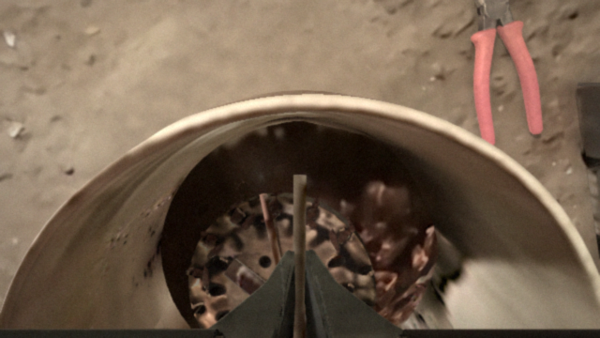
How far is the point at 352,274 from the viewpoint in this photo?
8.74 inches

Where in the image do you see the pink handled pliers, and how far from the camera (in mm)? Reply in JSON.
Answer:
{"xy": [519, 53], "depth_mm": 364}

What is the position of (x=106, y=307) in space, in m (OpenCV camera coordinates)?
(-0.112, 0.080, 0.215)

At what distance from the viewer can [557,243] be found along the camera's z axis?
0.498ft

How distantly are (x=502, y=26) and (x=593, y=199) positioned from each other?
0.217 m

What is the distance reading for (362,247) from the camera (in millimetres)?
222

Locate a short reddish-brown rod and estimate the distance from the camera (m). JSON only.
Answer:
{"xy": [271, 231], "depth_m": 0.221}

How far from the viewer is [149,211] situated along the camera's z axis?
24.2 centimetres

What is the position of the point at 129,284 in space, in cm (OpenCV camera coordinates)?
(-11.1, 7.5, 24.2)

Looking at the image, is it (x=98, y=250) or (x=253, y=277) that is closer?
(x=98, y=250)

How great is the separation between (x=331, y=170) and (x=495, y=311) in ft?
0.434

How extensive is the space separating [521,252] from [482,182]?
0.047 m

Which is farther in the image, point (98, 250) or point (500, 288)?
point (500, 288)

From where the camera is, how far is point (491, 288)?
0.750 ft

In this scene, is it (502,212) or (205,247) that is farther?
(205,247)

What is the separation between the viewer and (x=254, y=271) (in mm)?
231

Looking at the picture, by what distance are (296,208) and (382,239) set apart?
0.131m

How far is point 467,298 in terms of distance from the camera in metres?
0.255

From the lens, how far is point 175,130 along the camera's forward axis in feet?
0.420
